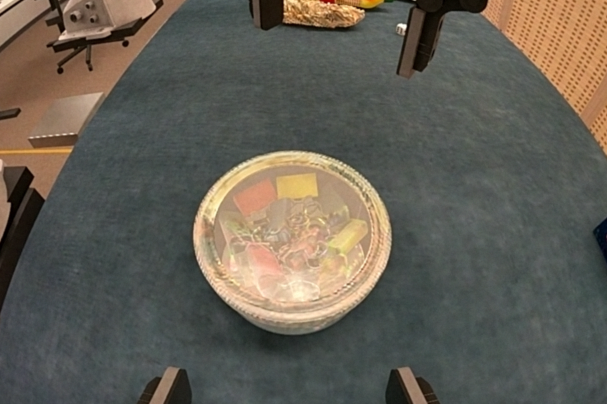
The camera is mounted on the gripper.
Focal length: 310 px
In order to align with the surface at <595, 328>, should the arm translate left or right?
right
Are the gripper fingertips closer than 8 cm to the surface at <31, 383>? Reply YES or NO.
NO
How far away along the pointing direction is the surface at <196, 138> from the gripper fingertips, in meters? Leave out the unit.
0.184
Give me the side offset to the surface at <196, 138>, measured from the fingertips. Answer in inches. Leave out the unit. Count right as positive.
-3.5
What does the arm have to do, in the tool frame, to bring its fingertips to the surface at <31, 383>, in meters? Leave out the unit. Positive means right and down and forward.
[-0.187, 0.066, 0.008]
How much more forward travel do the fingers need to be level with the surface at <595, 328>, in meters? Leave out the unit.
0.024
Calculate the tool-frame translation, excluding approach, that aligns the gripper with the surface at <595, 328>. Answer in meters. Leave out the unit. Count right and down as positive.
[0.259, 0.047]
